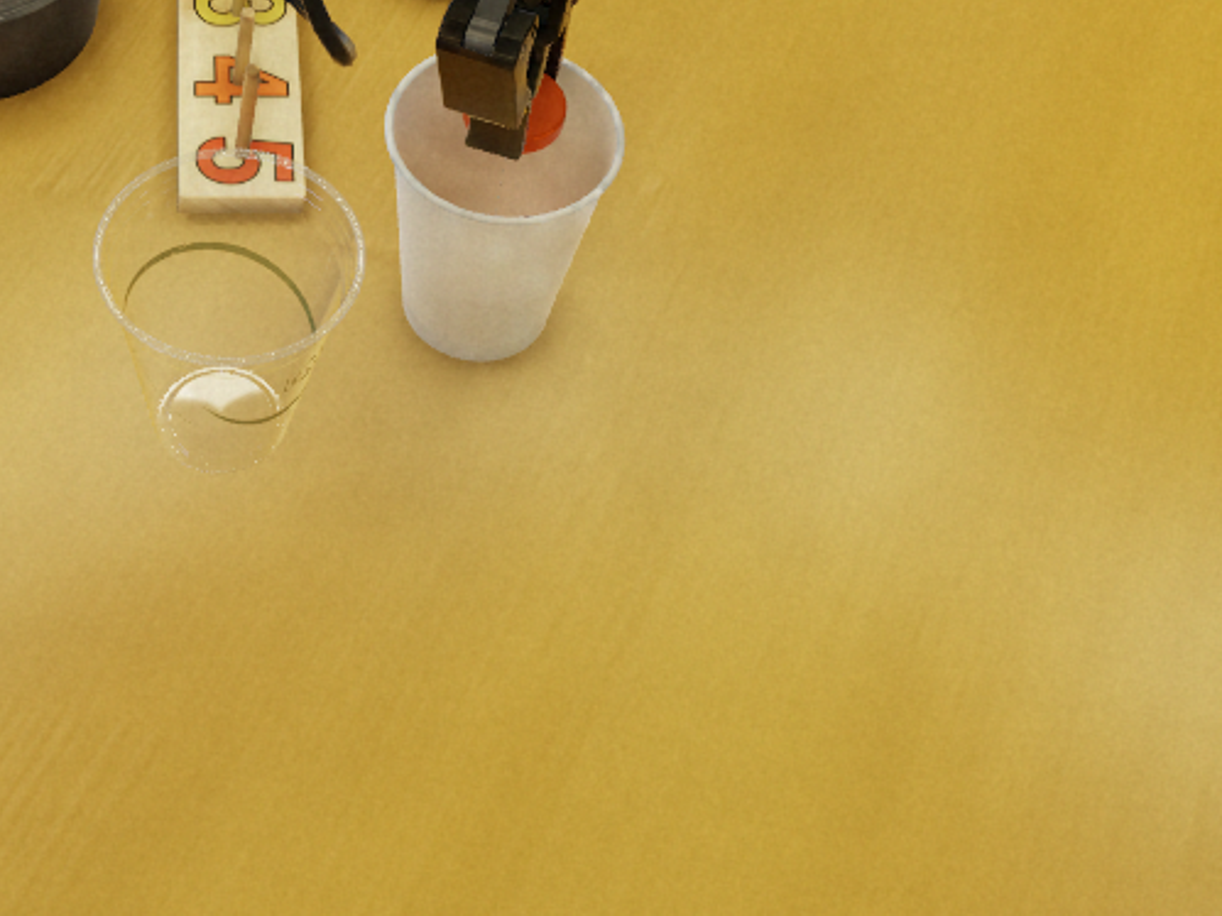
Ignore everything else; how wide is the clear plastic cup located at <192, 309>, in cm?
8.8 centimetres
